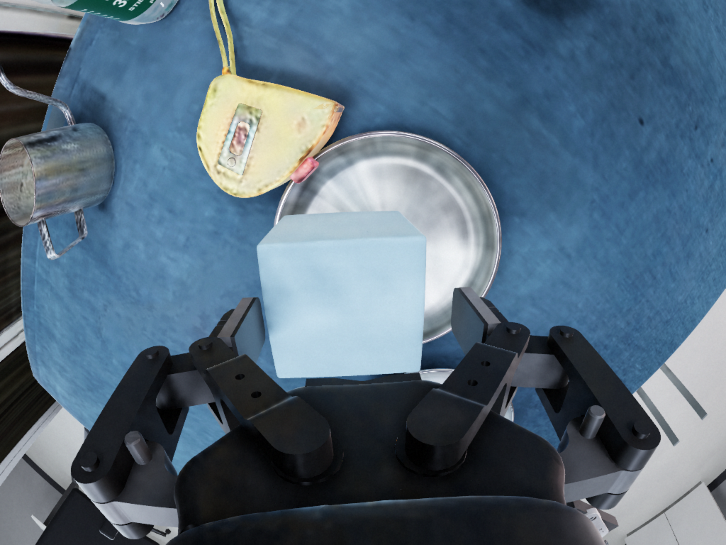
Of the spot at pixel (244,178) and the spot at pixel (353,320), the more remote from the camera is the spot at pixel (244,178).
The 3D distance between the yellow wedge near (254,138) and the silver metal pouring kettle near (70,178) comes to 14.0 cm.
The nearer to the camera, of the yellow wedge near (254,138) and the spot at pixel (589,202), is the yellow wedge near (254,138).
